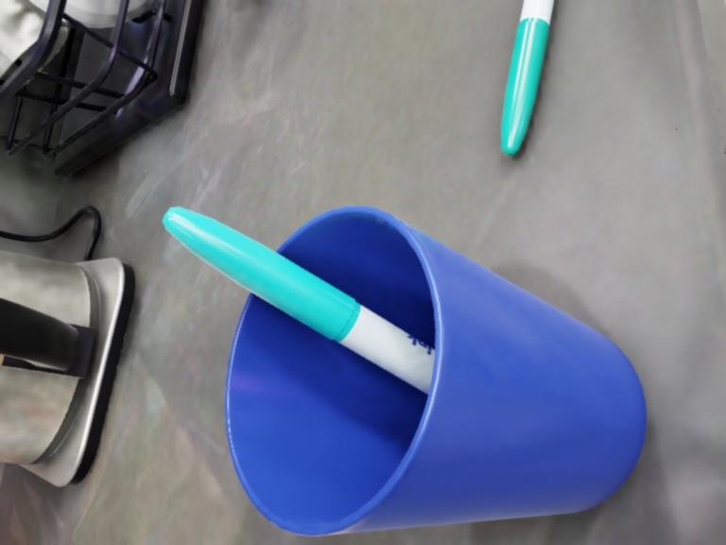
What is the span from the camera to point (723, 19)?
9.55 inches

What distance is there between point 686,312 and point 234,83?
1.147 ft

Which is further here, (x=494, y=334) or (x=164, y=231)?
(x=164, y=231)

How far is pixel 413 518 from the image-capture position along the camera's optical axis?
5.62 inches

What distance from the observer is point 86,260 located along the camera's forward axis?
1.861ft

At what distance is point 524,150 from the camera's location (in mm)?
259

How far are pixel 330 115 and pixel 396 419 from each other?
0.203 metres

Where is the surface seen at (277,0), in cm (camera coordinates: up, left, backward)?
(18.1, 5.7, -44.6)

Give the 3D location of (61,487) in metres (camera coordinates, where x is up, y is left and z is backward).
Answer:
(-0.159, 0.223, -0.495)

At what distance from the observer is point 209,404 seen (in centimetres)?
37.7

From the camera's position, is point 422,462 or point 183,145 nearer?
point 422,462

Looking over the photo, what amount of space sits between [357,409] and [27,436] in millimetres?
349

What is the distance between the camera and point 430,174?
0.294m

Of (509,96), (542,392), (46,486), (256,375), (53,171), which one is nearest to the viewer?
(542,392)

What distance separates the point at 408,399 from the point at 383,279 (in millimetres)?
47

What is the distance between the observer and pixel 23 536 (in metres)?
0.524

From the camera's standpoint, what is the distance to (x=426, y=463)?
129 millimetres
